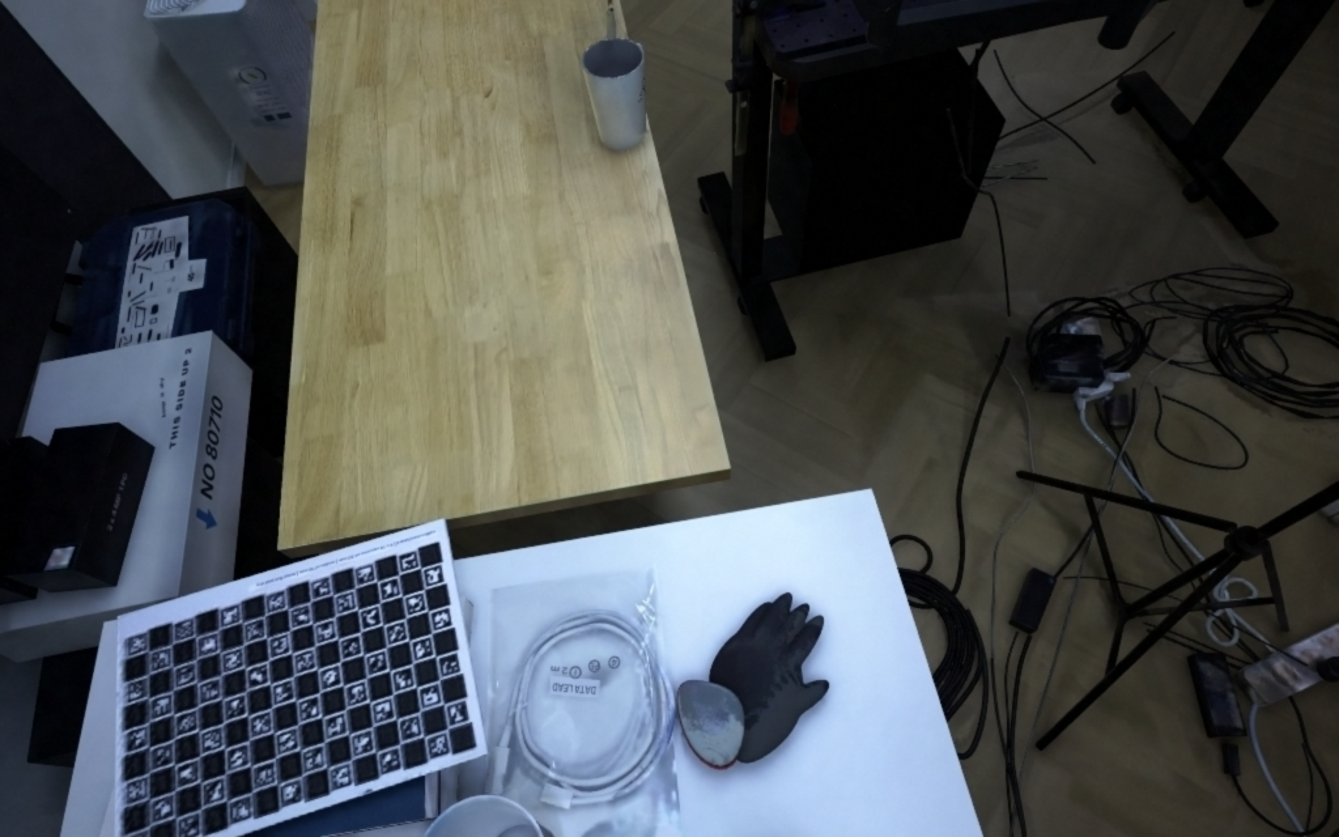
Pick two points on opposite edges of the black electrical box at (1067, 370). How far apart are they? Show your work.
Physical span ≈ 15.8 cm
Opposite edges: (1037, 390), (1104, 348)
Apparent span = sqrt((1104 - 1037)^2 + (390 - 348)^2) = 79 px
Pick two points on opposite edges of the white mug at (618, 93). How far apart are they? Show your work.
Physical span ≈ 7.7 cm
Opposite edges: (589, 95), (645, 93)
Apparent span = sqrt((645 - 589)^2 + (95 - 93)^2) = 56 px
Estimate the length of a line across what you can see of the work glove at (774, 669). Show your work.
Physical span ≈ 16.7 cm
Opposite edges: (694, 751), (823, 620)
Apparent span = sqrt((823 - 694)^2 + (751 - 620)^2) = 184 px
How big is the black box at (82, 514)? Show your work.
Physical span ≈ 22.3 cm
Opposite edges: (55, 592), (115, 422)
Apparent span = sqrt((115 - 55)^2 + (592 - 422)^2) = 180 px
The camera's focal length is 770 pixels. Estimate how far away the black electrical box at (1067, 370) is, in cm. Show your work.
Distance = focal length * physical span / apparent span = 770 * 15.8 / 79 = 154.0 cm
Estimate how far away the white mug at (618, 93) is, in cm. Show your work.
Distance = focal length * physical span / apparent span = 770 * 7.7 / 56 = 105.9 cm
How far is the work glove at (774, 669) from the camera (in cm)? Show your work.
Distance = focal length * physical span / apparent span = 770 * 16.7 / 184 = 69.9 cm
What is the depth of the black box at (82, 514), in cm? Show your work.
Distance = focal length * physical span / apparent span = 770 * 22.3 / 180 = 95.4 cm
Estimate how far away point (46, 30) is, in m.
1.462
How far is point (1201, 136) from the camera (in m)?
1.777
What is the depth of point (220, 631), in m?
0.671
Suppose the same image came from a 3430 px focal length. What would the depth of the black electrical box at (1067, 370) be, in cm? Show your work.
Distance = focal length * physical span / apparent span = 3430 * 15.8 / 79 = 686.0 cm
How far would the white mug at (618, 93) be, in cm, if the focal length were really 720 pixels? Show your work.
Distance = focal length * physical span / apparent span = 720 * 7.7 / 56 = 99.0 cm
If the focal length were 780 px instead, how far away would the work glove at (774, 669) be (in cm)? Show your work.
Distance = focal length * physical span / apparent span = 780 * 16.7 / 184 = 70.8 cm
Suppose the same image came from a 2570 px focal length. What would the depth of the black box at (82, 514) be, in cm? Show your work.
Distance = focal length * physical span / apparent span = 2570 * 22.3 / 180 = 318.4 cm
